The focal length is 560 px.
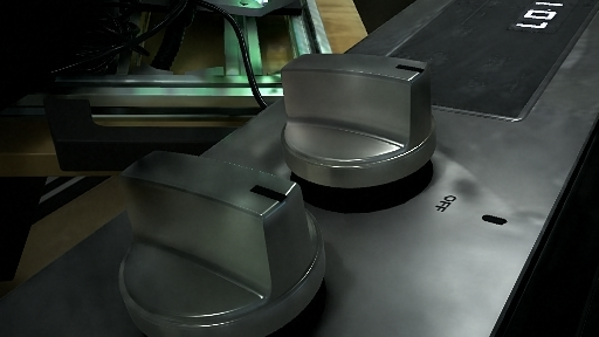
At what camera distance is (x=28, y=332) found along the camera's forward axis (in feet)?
0.51

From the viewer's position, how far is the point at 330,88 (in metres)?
0.18

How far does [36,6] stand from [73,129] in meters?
0.10

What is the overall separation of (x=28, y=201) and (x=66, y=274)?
636mm

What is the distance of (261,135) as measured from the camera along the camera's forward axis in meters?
0.24

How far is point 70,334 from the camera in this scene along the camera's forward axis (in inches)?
6.07

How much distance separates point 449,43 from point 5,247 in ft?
1.91

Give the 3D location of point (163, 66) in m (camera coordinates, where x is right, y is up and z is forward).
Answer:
(-0.139, 0.104, 0.572)

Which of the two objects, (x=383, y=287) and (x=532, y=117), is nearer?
(x=383, y=287)

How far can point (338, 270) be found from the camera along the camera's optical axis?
161 mm

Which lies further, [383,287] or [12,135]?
[12,135]

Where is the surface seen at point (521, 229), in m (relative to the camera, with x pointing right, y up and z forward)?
(0.065, -0.018, 0.165)

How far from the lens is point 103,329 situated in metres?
0.15

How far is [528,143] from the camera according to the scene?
0.20 m

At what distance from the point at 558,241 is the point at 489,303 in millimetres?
41

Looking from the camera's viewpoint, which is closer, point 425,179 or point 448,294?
point 448,294

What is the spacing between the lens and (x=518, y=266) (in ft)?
0.50
